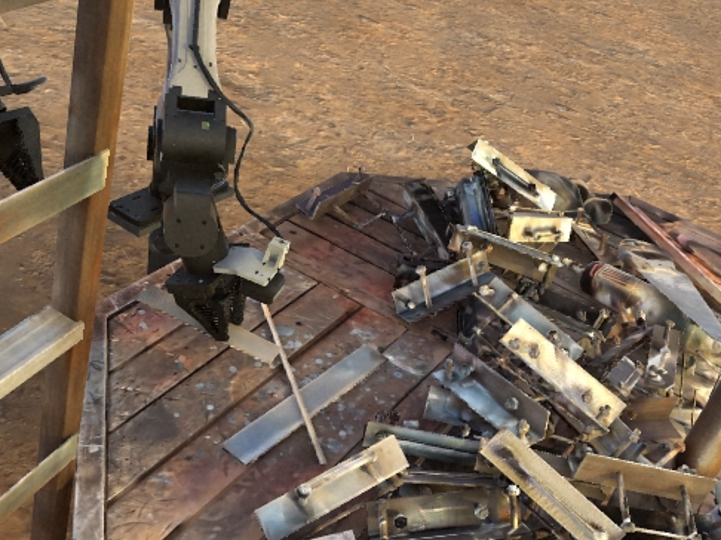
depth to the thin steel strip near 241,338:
110 centimetres.
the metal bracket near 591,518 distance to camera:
92 centimetres.
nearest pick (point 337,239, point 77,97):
Point 77,97.
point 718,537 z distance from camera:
102 centimetres.
